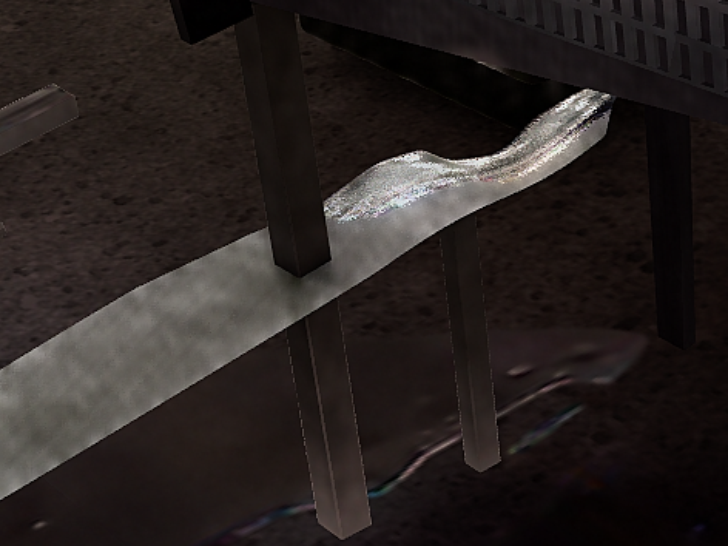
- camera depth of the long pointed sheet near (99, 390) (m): 1.9
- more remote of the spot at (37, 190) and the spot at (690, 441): spot at (37, 190)
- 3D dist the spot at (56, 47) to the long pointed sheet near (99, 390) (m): 1.4
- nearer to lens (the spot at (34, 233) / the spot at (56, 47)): spot at (34, 233)
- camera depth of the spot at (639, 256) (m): 2.6
